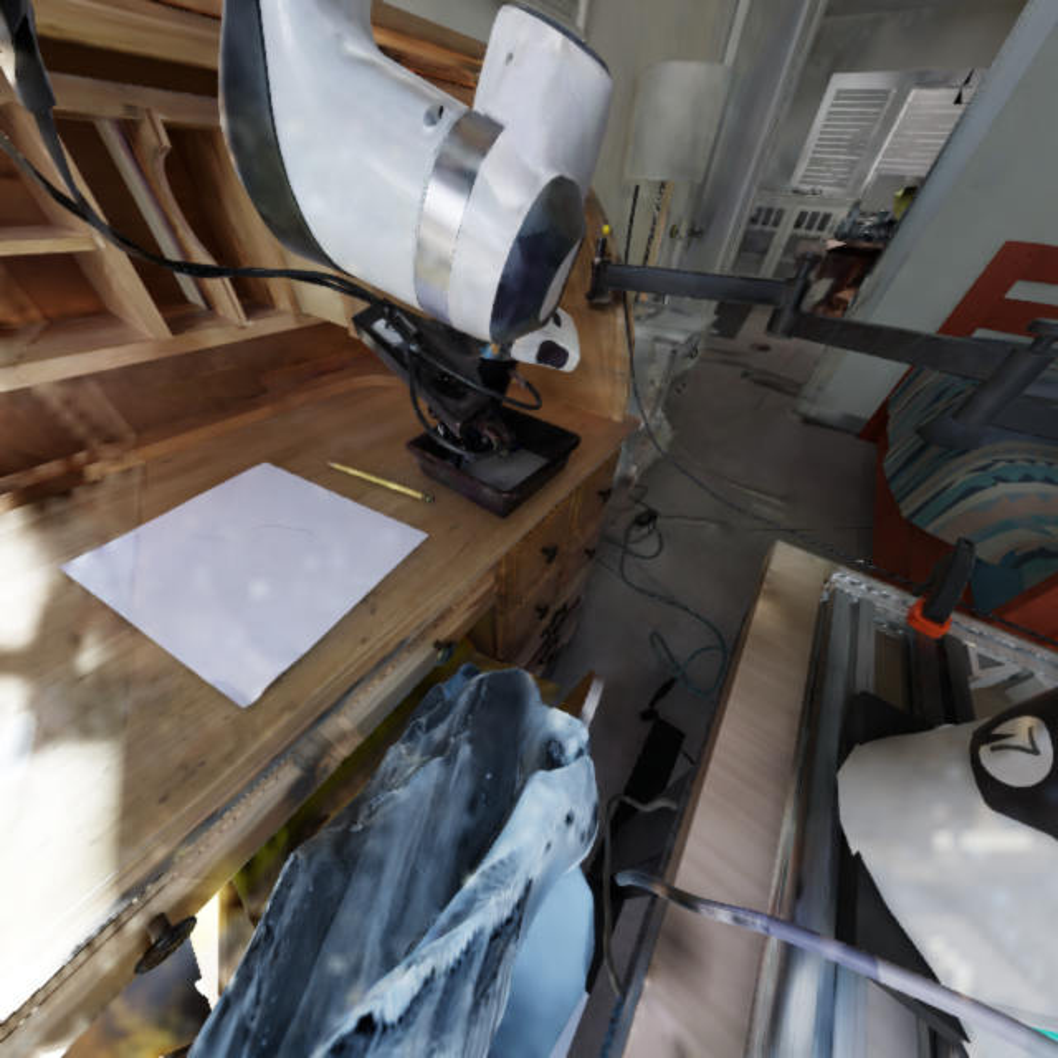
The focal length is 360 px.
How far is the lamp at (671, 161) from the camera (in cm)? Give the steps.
True size ≈ 24.7 cm
Opposite edges: (630, 150), (705, 171)
Size in the image = √((705 − 630)² + (171 − 150)²) = 78 px
Distance from the camera = focal length × true size / size in the image = 360 × 24.7 / 78 = 114.0 cm
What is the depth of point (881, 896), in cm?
20.6
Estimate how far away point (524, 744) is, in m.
0.268
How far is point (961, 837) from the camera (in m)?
0.179
